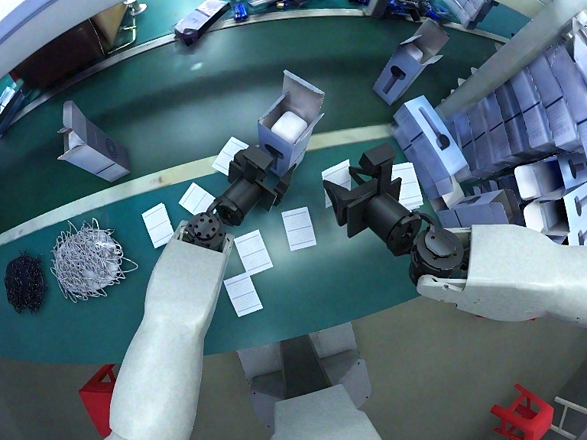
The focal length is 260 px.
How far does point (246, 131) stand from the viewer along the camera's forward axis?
57.5cm

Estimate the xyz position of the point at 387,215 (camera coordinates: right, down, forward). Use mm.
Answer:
(124, -7, 330)

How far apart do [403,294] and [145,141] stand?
0.725 m

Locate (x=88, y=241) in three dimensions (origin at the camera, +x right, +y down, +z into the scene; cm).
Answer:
(-48.1, 4.9, 47.5)

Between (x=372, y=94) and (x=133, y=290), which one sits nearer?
(x=133, y=290)

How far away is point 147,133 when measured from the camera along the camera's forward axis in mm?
556

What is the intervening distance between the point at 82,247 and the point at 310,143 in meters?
0.599

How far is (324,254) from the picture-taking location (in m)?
0.553

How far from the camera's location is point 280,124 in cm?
38.3

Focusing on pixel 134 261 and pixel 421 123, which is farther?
pixel 134 261

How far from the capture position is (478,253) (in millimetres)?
240

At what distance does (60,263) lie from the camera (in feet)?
1.529

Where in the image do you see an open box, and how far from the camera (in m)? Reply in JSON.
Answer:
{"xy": [397, 66], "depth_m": 0.490}

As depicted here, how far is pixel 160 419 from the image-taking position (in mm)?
187

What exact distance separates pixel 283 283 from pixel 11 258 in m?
0.887

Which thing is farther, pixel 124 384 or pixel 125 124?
pixel 125 124

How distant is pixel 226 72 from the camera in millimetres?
591

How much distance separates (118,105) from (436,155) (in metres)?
0.810
